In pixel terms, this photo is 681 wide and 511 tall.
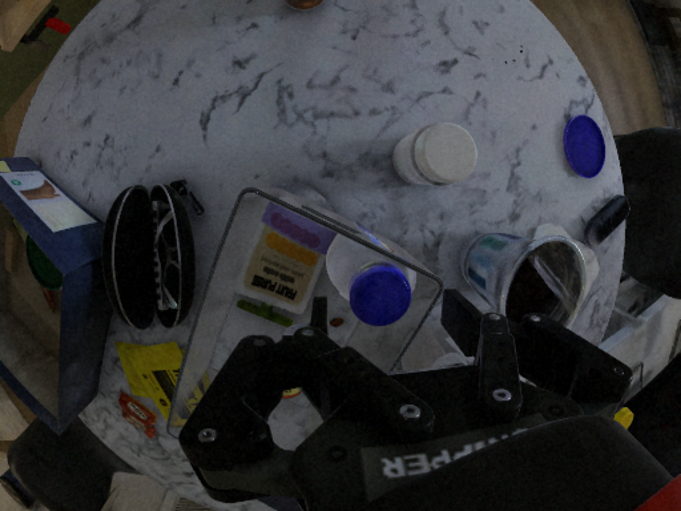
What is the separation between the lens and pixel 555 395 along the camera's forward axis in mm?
68

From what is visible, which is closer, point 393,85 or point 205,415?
point 205,415

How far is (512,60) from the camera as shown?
0.278 metres

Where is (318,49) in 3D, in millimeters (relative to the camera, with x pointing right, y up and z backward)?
(-23, 219, -274)

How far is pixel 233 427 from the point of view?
0.064 meters

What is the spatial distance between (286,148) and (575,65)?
412 millimetres

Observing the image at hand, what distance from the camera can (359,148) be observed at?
0.302 m

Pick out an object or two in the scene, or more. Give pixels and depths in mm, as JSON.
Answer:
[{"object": "white pill bottle", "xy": [406, 165], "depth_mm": 256}, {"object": "red packet", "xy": [141, 410], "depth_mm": 368}, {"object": "blue lid", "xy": [592, 156], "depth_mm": 306}, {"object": "teal cup", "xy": [487, 262], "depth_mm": 259}]

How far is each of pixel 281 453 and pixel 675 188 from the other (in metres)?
0.850

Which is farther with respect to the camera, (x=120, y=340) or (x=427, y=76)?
(x=120, y=340)

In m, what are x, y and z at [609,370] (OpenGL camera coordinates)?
(0.089, -0.038, -0.068)

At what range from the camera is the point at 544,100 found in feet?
0.952

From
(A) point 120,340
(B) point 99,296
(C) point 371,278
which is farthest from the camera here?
(A) point 120,340

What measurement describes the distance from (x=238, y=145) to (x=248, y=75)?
8.0 centimetres

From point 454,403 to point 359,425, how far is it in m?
0.027

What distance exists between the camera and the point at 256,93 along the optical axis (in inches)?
11.14

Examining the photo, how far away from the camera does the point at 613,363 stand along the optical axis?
0.070 metres

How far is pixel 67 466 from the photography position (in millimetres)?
651
